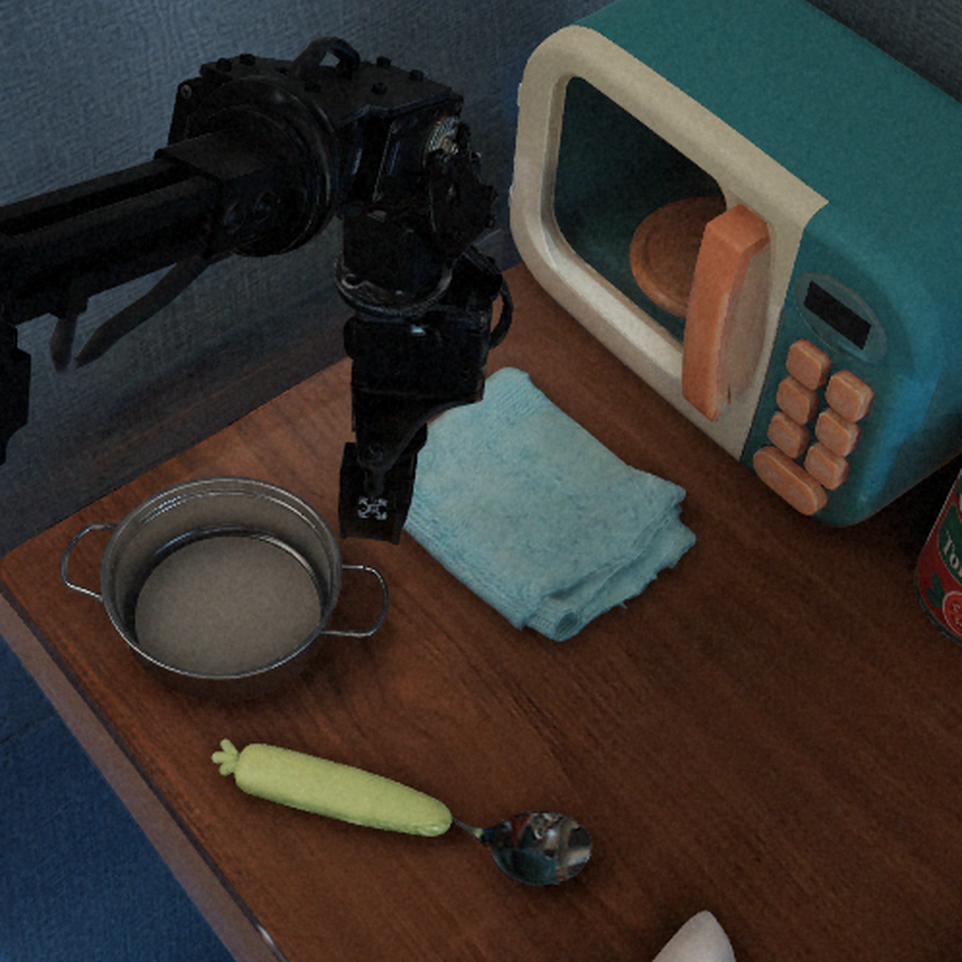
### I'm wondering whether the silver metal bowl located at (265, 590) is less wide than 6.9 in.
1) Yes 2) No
1

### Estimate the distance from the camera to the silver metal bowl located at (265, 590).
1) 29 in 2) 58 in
1

